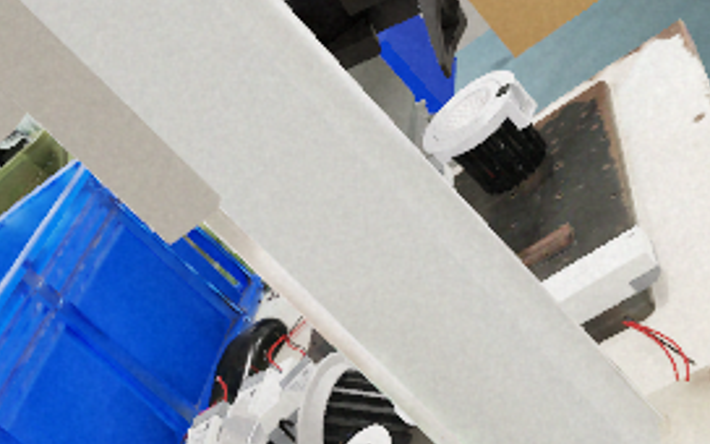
Prompt: At what distance from the camera does the grey column at (x=231, y=56) appear?
Response: 39.5cm

Prompt: I want to know how far the grey column at (x=231, y=56) is from the white driver box at (x=627, y=275).
Response: 32.1cm

Prompt: Between the point at (x=405, y=440) and the point at (x=259, y=325), how much farther out is the latter?
Response: 32.4cm

Prompt: How far away does the point at (x=199, y=139) sit from the point where this was shot?
Response: 41.6cm

Prompt: If I'm looking through this camera, how far away is the white driver box at (x=627, y=275)?
Response: 62.4cm

